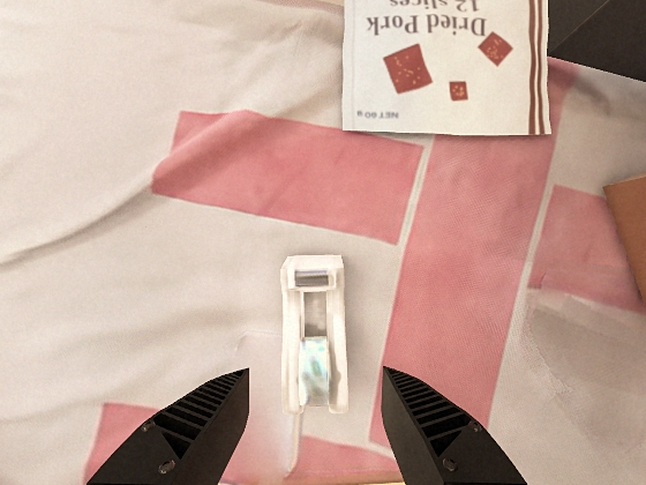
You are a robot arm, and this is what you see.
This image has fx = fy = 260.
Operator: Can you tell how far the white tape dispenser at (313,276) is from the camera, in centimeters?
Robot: Looks like 17.1 centimeters.
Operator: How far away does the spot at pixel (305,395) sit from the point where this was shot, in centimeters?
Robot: That's 16.2 centimeters.
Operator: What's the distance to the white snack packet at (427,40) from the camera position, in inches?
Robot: 8.6 inches.
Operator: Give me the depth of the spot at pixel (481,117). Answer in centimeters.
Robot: I'd say 21.8 centimeters.
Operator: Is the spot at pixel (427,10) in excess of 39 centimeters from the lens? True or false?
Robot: False.
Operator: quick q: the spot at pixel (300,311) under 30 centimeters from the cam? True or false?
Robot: True.
